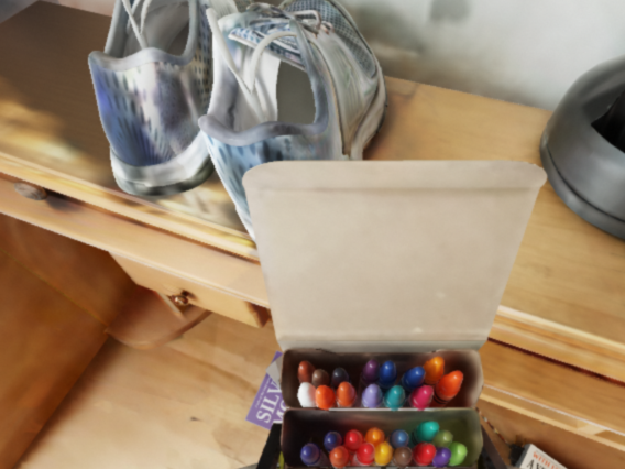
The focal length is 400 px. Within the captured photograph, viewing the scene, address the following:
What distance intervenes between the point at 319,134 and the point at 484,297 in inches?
5.77

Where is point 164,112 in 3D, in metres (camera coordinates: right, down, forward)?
(-0.095, -0.078, 0.286)

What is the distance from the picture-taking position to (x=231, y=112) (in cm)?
26.4

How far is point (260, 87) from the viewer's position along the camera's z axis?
1.087 feet

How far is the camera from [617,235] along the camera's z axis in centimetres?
27.0

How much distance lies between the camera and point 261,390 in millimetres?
567

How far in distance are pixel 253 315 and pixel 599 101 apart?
0.419m

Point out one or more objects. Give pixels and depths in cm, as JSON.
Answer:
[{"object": "dark grey desk lamp", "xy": [618, 131], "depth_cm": 28.7}]

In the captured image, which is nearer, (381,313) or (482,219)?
(482,219)

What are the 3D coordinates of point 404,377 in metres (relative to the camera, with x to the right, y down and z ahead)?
(0.035, 0.054, 0.146)

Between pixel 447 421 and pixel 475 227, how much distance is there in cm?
9.8

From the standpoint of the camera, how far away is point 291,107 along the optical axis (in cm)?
35.8

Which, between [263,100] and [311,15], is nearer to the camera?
[263,100]

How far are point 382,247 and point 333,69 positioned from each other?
20.8 cm

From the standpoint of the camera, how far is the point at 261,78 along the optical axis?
346 millimetres

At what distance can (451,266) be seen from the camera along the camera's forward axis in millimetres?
114

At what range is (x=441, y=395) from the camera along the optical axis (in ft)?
0.473

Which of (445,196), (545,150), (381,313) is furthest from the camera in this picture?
(545,150)
